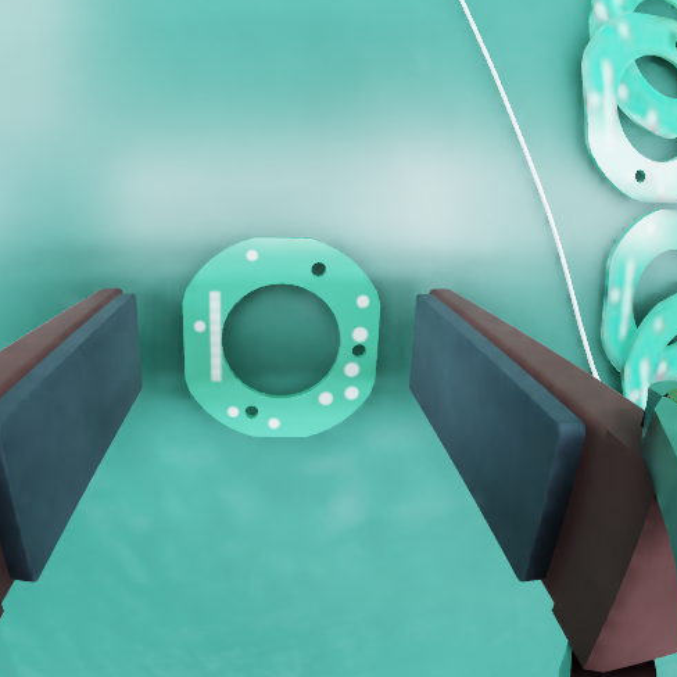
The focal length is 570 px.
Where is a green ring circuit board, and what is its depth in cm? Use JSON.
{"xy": [273, 415], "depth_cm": 12.1}
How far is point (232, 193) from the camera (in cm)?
10.8
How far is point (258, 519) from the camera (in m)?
0.13
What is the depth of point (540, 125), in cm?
10.2
